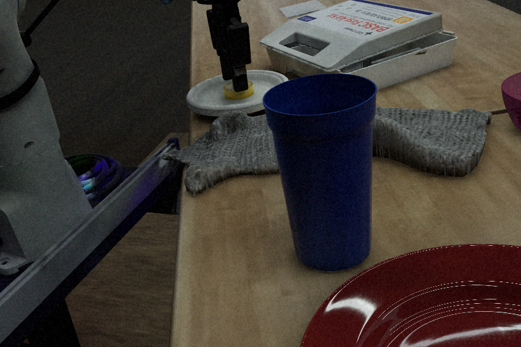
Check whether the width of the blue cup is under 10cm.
Yes

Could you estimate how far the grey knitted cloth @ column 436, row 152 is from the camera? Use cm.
~60.1cm

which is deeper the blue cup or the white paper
The white paper

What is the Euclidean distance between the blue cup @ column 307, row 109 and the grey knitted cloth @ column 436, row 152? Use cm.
~17.8cm

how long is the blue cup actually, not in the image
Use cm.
~16.4cm

